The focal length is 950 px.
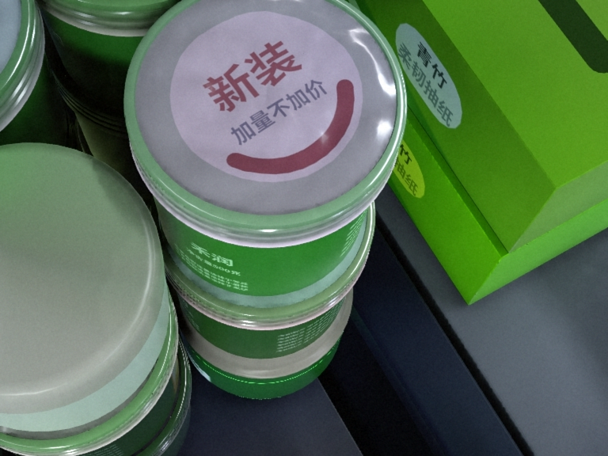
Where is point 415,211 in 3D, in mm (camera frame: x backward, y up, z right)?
(-567, 10, 66)

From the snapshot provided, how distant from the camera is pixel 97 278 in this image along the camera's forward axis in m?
0.316

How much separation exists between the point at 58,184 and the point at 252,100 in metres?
0.073

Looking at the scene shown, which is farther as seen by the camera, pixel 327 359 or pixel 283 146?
pixel 327 359

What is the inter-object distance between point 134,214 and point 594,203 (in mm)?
266

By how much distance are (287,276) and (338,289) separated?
3.6cm

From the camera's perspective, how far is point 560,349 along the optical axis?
555mm

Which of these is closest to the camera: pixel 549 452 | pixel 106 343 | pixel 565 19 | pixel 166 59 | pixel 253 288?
pixel 106 343

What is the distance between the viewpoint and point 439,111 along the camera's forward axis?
1.577ft

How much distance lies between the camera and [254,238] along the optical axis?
32.0 centimetres

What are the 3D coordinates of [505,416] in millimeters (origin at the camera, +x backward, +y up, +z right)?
(-545, -108, 116)

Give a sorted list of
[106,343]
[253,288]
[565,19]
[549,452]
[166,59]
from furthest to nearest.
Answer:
[549,452]
[565,19]
[253,288]
[166,59]
[106,343]

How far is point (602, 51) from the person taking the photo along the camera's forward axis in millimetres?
436

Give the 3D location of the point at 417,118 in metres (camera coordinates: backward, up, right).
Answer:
(-0.511, 0.059, 0.061)

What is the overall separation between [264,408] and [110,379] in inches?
9.79

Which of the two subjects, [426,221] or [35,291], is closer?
[35,291]

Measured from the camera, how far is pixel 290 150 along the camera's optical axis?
321 millimetres

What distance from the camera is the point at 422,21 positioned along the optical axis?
1.482 ft

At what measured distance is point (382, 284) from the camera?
0.558 metres

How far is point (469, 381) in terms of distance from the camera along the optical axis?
539 mm

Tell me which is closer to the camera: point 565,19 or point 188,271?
point 188,271

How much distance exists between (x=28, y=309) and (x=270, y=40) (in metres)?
0.124

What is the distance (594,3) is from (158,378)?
0.264 m
